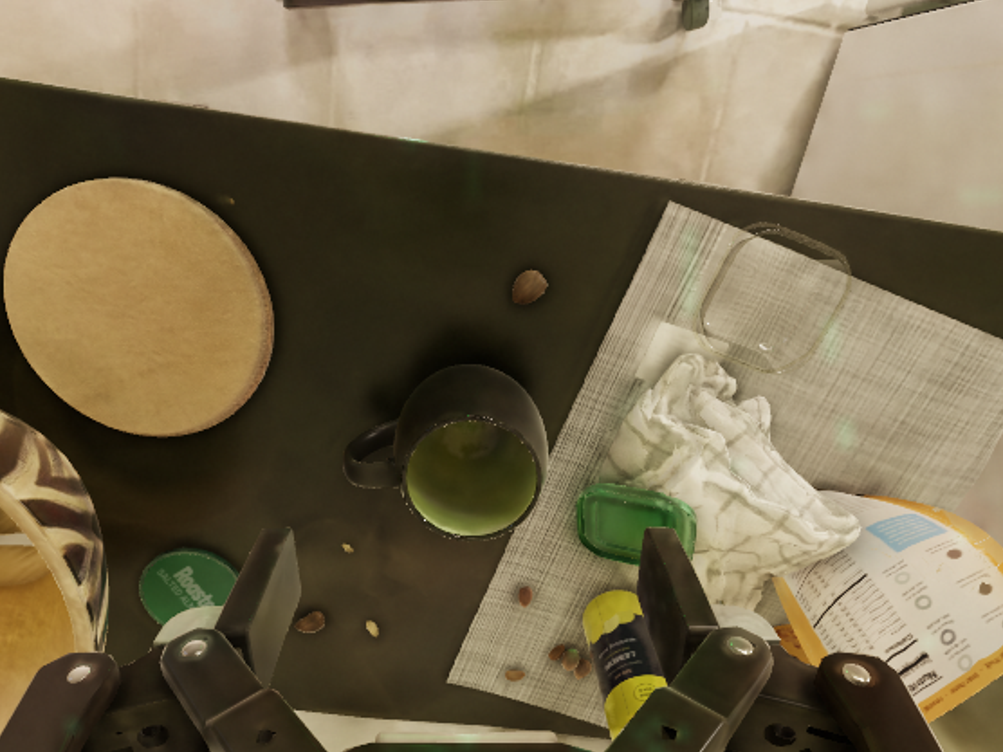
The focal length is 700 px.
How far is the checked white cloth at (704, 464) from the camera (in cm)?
52.0
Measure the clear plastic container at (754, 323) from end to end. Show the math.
True size ≈ 9.1 cm
Endpoints: (740, 365), (804, 236)
Size in pixels = √((804 − 740)² + (365 − 236)²) = 144 px
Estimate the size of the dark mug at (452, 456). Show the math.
True size ≈ 11.3 cm
Endpoints: (416, 517), (503, 372)
Size in pixels = √((503 − 416)² + (517 − 372)²) = 169 px
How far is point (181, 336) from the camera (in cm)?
49.5
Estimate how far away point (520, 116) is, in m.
1.125
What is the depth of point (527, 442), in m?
0.422
